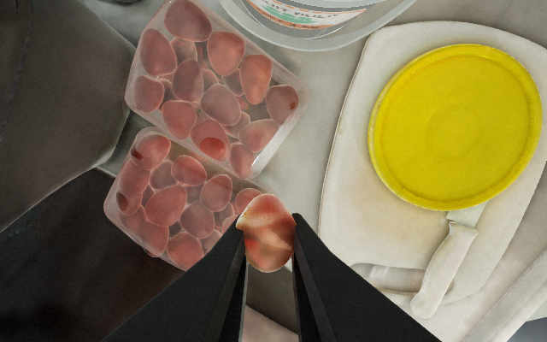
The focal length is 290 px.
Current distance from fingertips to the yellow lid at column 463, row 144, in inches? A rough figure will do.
11

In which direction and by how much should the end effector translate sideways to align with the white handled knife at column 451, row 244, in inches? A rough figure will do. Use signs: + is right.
8

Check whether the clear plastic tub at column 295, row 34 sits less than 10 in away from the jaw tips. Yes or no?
Yes

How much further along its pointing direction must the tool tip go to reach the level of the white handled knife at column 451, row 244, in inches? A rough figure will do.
5

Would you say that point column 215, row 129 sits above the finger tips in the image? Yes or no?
Yes

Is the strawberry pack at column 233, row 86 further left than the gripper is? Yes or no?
Yes

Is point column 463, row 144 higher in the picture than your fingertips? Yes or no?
Yes

